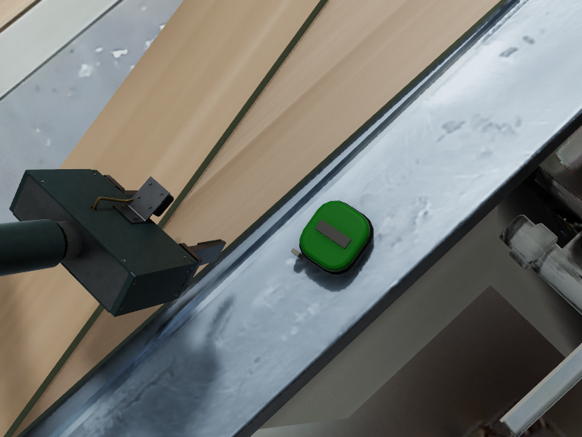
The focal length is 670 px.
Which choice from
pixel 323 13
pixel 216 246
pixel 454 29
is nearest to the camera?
pixel 216 246

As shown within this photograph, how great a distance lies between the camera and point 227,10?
827 mm

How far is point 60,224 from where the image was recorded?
552mm

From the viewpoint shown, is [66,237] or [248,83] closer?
[66,237]

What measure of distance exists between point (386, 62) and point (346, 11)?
87 mm

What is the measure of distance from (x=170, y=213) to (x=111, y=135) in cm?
13.0

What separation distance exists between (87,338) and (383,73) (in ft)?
1.500

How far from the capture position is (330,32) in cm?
79.9

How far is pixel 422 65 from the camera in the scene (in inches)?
29.82

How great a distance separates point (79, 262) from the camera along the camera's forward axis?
56.4 centimetres

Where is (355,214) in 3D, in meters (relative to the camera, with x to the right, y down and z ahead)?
(0.068, -0.004, 0.710)

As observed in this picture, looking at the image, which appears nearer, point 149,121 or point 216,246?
point 216,246

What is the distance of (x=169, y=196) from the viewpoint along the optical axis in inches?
24.57

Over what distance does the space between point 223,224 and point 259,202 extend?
0.049 meters

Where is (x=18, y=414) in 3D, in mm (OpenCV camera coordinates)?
(-308, 222, 762)

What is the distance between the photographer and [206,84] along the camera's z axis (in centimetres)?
80.8

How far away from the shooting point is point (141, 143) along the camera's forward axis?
811mm
